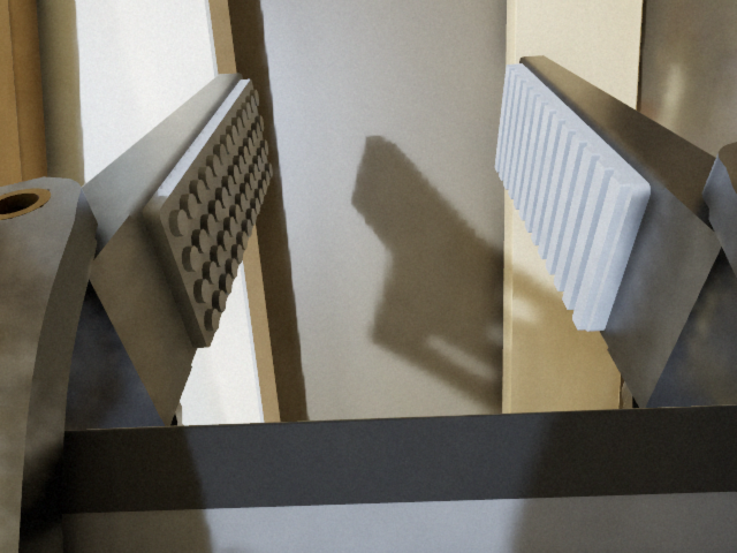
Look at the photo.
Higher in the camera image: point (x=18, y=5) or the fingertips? Point (x=18, y=5).
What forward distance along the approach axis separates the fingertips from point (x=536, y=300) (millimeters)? 8 mm.
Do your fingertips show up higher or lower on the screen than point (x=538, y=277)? Higher.
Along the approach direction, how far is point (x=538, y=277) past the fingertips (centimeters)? 1.1 cm.
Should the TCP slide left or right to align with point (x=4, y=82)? Left.
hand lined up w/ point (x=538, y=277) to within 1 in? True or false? False.
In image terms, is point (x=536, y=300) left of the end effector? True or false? False.
